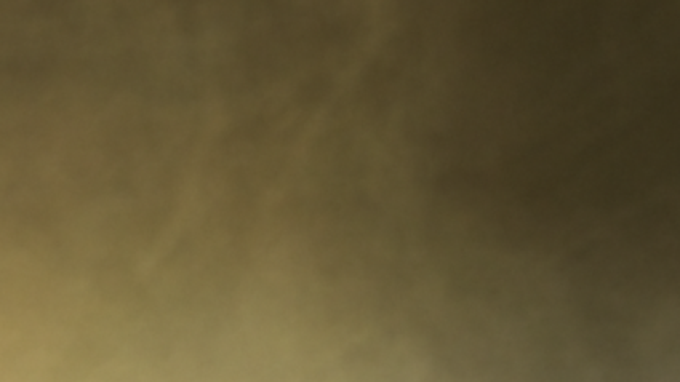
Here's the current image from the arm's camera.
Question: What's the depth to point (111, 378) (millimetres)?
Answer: 187 mm

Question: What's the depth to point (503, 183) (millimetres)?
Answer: 174 mm

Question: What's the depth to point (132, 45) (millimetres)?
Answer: 186 mm

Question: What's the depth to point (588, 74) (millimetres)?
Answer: 171 mm

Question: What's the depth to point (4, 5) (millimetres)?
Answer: 190 mm

